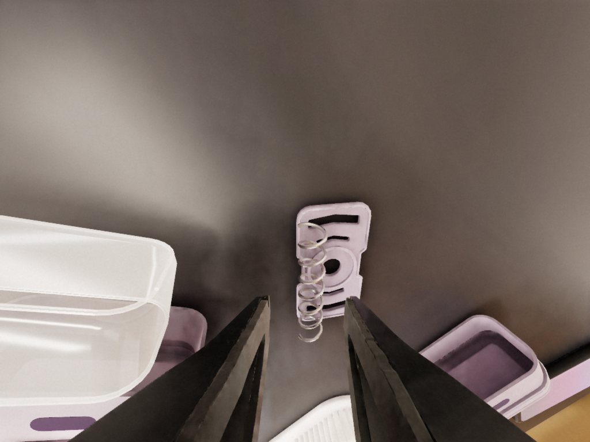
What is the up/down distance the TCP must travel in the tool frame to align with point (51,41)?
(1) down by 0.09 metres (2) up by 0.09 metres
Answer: (2) up by 0.09 metres
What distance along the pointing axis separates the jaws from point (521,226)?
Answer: 0.06 metres
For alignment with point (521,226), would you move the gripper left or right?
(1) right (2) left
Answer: (1) right
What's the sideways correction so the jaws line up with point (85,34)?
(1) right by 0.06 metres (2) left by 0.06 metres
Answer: (2) left by 0.06 metres
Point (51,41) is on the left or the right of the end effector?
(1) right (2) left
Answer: (2) left
